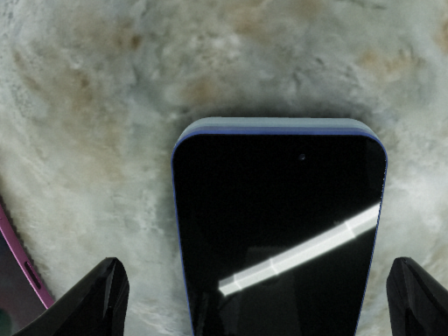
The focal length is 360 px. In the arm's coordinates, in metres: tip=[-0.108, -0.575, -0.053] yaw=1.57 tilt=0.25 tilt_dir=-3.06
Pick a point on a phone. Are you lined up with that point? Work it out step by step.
Phone: at (299, 275)
Spot straight below the gripper: (257, 233)
Error right in the picture ~ 0.016 m
Error up in the picture ~ -0.019 m
Picture right, in the arm's axes = (cos(yaw), sin(yaw)) = (cos(1.57), sin(1.57)) = (0.001, 1.000)
Picture up, in the arm's axes = (-sin(yaw), cos(yaw)) = (-1.000, 0.001)
Move = error right * picture right + error up * picture up = 0.016 * (0.001, 1.000) + (-0.019) * (-1.000, 0.001) = (0.019, 0.016) m
Goal = tip + move = (-0.108, -0.575) + (0.019, 0.016) = (-0.089, -0.559) m
Length of the move = sqrt(0.019**2 + 0.016**2) = 0.025 m
Lined up (within 0.02 m)? 0.025 >= 0.02, so no
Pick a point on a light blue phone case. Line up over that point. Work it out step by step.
Light blue phone case: at (238, 121)
Spot straight below the gripper: (257, 233)
Error right in the picture ~ -0.007 m
Error up in the picture ~ 0.038 m
Picture right, in the arm's axes = (cos(yaw), sin(yaw)) = (cos(1.57), sin(1.57)) = (0.001, 1.000)
Picture up, in the arm's axes = (-sin(yaw), cos(yaw)) = (-1.000, 0.001)
Move = error right * picture right + error up * picture up = -0.007 * (0.001, 1.000) + 0.038 * (-1.000, 0.001) = (-0.038, -0.007) m
Goal = tip + move = (-0.108, -0.575) + (-0.038, -0.007) = (-0.146, -0.582) m
Length of the move = sqrt((-0.038)**2 + (-0.007)**2) = 0.039 m
Lined up before moving (within 0.02 m)? 0.039 >= 0.02, so no
